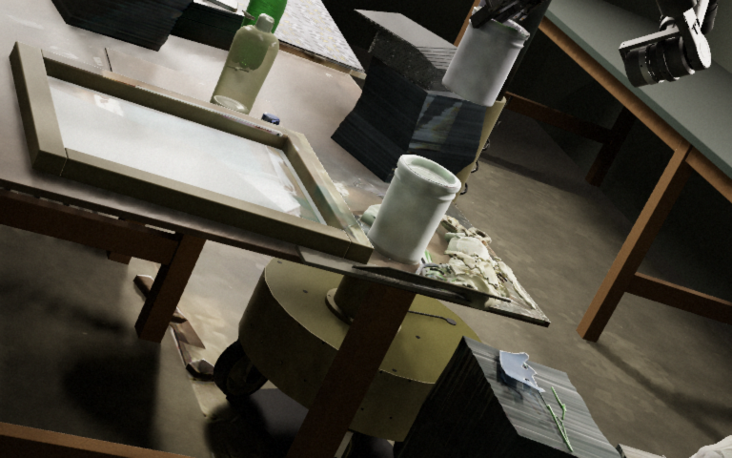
which is nearer, the white jar at 410,208 or the spot at 276,377 Answer: the white jar at 410,208
which is nearer, the beige bottle at 241,79 or the spot at 249,329 Answer: the beige bottle at 241,79
which is nearer, the spot at 72,136 or the spot at 415,57 Answer: the spot at 72,136
